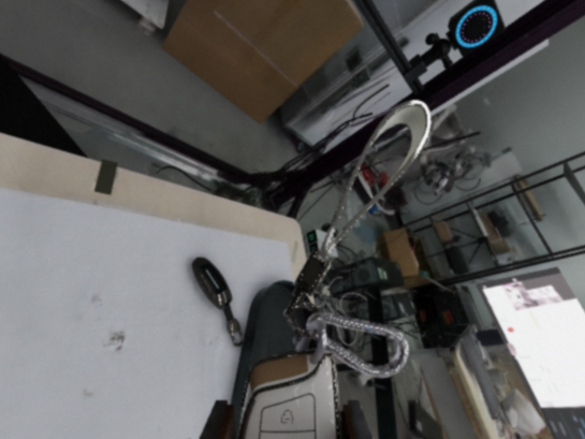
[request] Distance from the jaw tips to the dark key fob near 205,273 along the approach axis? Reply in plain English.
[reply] Around 30.8 centimetres forward.
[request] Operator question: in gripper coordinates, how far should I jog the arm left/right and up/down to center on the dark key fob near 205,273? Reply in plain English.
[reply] The alignment correction needed for the dark key fob near 205,273 in the gripper's frame is 14.1 centimetres to the left and 6.2 centimetres down.
